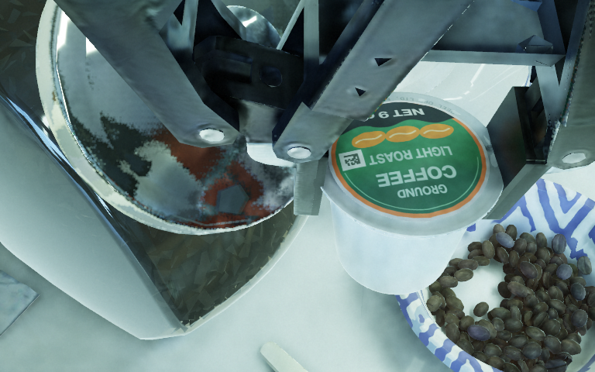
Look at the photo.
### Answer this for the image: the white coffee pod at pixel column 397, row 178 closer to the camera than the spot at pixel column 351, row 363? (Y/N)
Y.

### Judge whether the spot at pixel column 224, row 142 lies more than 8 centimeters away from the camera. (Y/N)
Y.

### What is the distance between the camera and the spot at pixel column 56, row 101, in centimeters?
20.0 centimeters.

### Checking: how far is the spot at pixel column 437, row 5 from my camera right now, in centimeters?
7.9 centimeters.

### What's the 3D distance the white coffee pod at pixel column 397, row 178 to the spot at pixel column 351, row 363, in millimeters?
201 millimeters.

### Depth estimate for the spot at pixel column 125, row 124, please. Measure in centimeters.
21.2 centimeters.

